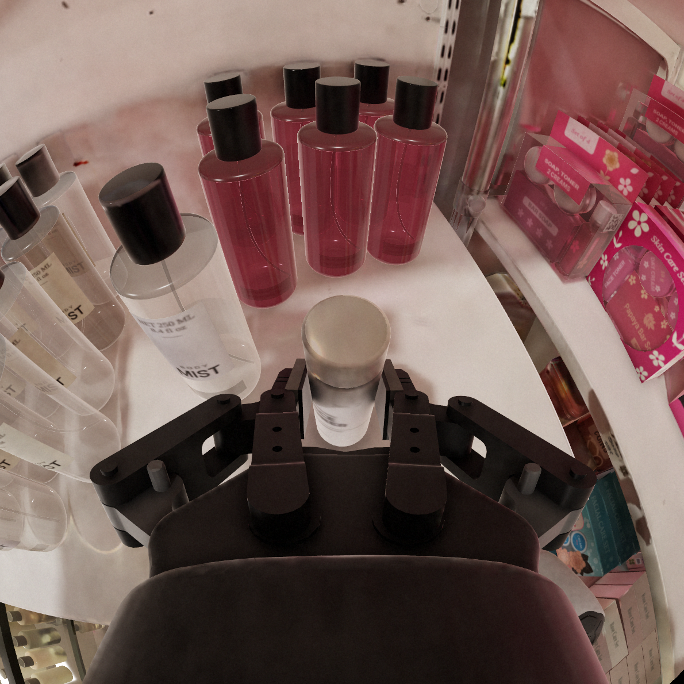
(1) Distance of the clear bottle at 18,523 from the lens, in millimeters?
Solution: 113 millimetres, roughly.
(2) Would the spot at pixel 232,507 be farther from the viewpoint than the window box at 640,253?
Solution: No
(3) How far is the dark pink bottle at 340,221 from me, looking through this camera, in millimeters?
Solution: Depth: 228 millimetres.
(4) In terms of distance from the camera, does the spot at pixel 298,468 exceed the spot at pixel 385,331?
Solution: No
